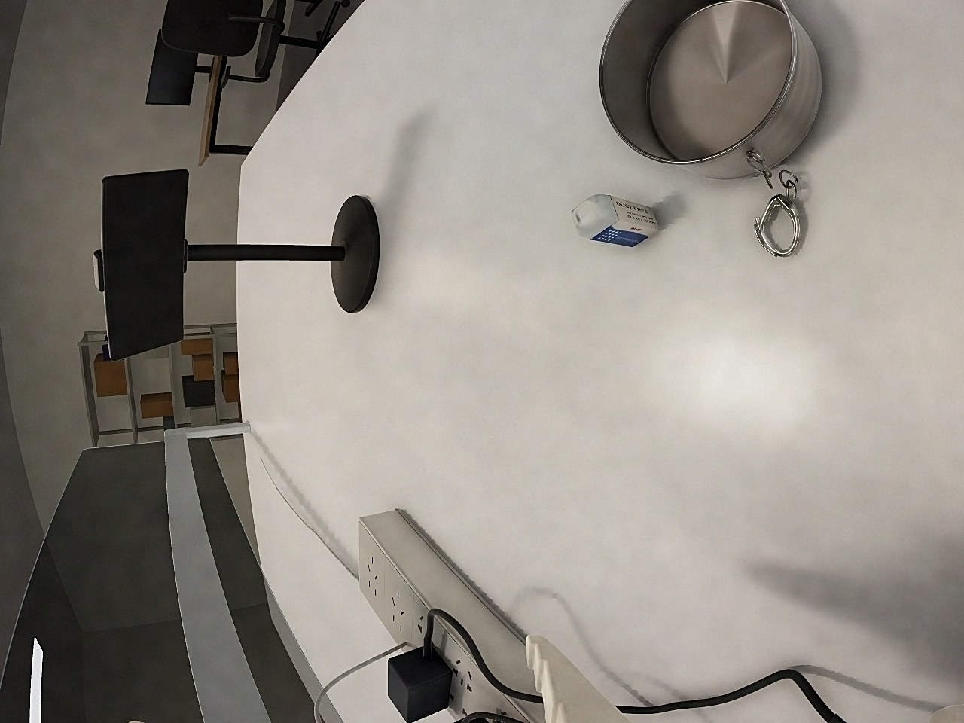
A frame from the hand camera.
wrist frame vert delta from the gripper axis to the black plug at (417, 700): down: 137 mm
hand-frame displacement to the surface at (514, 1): right: 21 mm, up: 294 mm, forward: 132 mm
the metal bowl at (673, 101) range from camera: 170 mm
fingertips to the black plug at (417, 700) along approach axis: 103 mm
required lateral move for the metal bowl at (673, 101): right
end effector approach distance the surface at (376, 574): 208 mm
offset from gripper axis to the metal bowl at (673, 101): right: 79 mm, up: 191 mm
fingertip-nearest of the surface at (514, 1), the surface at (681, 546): the surface at (681, 546)
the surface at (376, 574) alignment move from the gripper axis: left: 82 mm, down: 102 mm
